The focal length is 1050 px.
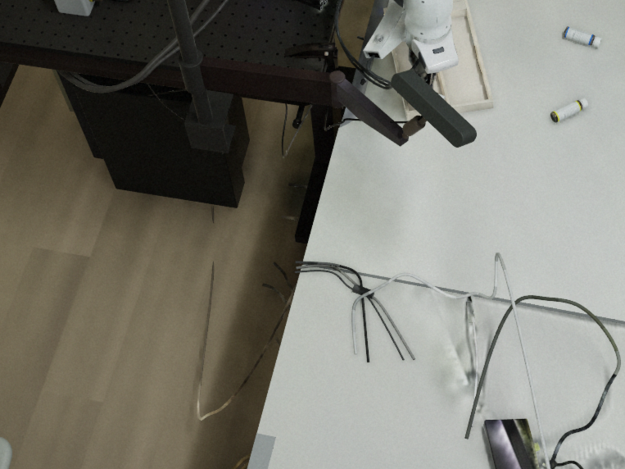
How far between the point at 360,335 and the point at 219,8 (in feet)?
2.499

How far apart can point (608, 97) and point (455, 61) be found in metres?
0.407

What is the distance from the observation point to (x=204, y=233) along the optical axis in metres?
2.888

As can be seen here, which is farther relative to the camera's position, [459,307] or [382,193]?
[382,193]

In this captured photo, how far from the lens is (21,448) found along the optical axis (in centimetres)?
262.3

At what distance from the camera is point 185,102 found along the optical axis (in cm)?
250.5

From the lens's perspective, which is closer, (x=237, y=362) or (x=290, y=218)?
(x=237, y=362)

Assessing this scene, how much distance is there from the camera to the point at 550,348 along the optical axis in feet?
6.244

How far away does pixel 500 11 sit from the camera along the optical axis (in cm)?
228.6

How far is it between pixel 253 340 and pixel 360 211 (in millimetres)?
776

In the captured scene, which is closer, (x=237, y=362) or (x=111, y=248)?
(x=237, y=362)

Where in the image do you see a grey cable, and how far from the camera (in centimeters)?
[427, 283], 193.1 centimeters

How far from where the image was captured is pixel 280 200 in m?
2.925

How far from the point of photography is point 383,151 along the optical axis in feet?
6.981

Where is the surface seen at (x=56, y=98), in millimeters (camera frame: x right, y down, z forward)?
(-764, -404, 3139)

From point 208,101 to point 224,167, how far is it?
680 millimetres

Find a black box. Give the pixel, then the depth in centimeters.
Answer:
(510, 445), 179.4 centimeters

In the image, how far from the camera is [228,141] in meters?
2.185

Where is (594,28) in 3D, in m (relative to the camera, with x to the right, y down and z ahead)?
(0.607, -0.443, 2.250)
